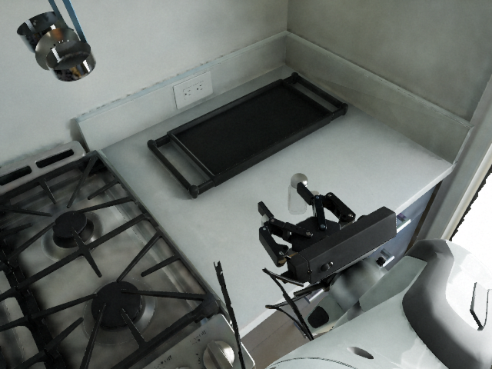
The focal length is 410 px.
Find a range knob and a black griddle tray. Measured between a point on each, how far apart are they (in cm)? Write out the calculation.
Range knob: pixel (215, 360), depth ≈ 66.1 cm
Black griddle tray: pixel (250, 132), depth ≈ 105.9 cm
Offset in the image plane ≈ 42.4 cm
Depth offset = 105.9 - 66.1 = 39.8 cm
Straight-line distance = sqrt(offset in the image plane^2 + depth offset^2) = sqrt(42.4^2 + 39.8^2) = 58.2 cm
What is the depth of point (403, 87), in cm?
103.4
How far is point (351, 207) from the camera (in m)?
0.908
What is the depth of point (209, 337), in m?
0.695
